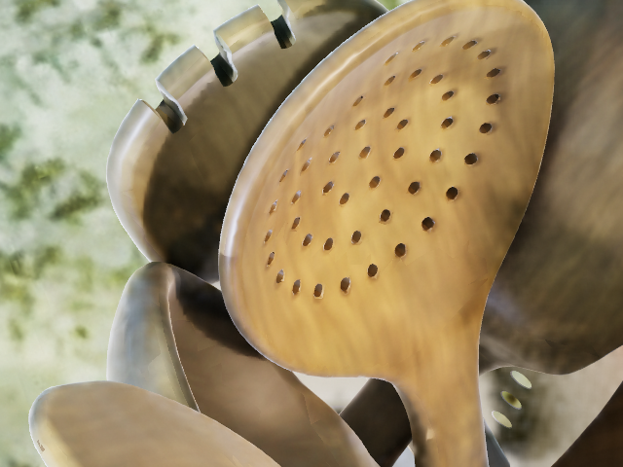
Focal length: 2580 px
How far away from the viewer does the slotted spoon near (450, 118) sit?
Approx. 48.9 cm.
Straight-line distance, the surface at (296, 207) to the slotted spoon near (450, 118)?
Approx. 3.9 cm.
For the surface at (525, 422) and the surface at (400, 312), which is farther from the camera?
The surface at (525, 422).
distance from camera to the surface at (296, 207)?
Approx. 46.9 cm.
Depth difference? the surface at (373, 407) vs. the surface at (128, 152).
Approx. 11.5 cm.
